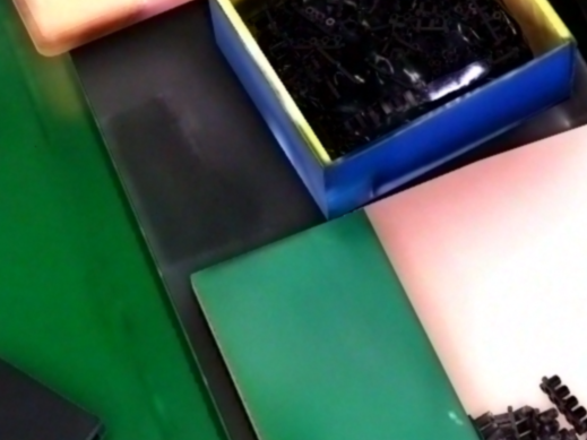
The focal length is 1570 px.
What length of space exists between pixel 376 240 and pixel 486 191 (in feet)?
0.347

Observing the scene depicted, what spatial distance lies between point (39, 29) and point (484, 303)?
0.433 m

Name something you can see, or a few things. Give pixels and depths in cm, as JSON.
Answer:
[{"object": "green slab", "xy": [279, 334], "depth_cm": 115.8}]

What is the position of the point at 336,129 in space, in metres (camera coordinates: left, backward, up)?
(-0.033, -1.208, 0.069)

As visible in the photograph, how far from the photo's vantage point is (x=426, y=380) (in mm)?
1137

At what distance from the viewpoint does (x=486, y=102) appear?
1.221 meters

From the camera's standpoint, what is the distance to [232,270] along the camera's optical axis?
1.184 metres

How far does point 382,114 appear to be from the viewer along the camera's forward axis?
4.003 feet

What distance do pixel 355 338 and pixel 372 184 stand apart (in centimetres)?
13.6

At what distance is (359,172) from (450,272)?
0.340ft

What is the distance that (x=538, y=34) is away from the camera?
4.138 feet

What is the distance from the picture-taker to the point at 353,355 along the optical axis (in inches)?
45.20

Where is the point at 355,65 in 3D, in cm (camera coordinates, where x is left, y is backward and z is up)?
(-4.9, -124.5, 12.1)

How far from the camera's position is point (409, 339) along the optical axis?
1.153 meters

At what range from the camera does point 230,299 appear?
117.3cm
